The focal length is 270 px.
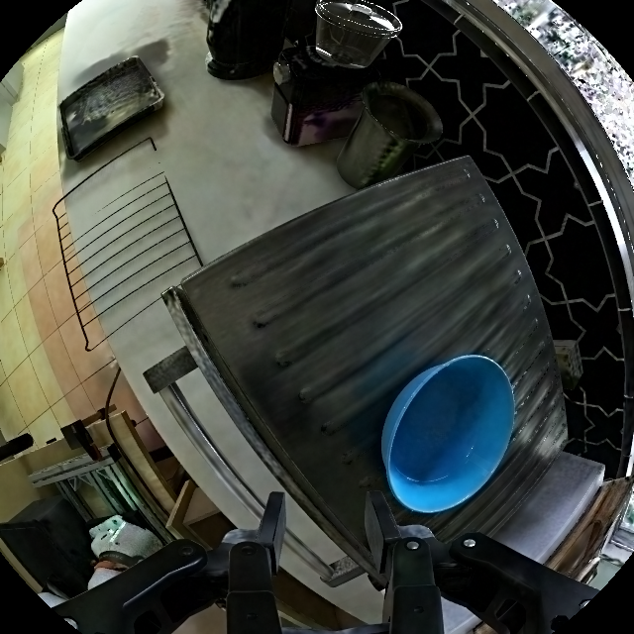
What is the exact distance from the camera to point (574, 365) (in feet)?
0.98

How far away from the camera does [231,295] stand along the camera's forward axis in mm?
165

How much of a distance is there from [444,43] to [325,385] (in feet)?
1.59

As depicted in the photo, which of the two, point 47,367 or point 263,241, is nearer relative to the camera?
point 263,241

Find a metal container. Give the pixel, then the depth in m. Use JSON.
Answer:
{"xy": [401, 134], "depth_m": 0.383}

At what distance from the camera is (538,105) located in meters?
0.18

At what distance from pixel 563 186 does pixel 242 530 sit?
0.46 m

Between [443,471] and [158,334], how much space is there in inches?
16.59

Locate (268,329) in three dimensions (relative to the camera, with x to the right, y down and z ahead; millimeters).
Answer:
(-30, 8, 168)

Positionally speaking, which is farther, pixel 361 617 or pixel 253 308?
pixel 361 617

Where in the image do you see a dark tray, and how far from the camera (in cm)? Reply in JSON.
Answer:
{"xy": [138, 99], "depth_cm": 37.6}

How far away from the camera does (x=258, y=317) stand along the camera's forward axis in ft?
0.55

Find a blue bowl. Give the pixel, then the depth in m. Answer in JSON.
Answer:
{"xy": [467, 429], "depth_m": 0.193}

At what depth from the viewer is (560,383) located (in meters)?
0.24

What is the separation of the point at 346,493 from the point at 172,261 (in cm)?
40.4

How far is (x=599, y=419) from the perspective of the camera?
0.916 ft

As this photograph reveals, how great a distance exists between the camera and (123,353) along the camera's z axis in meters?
0.37

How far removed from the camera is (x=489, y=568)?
0.139ft

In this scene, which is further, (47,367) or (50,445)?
(47,367)

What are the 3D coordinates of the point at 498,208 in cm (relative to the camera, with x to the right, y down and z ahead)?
(18.8, -11.2, 22.2)
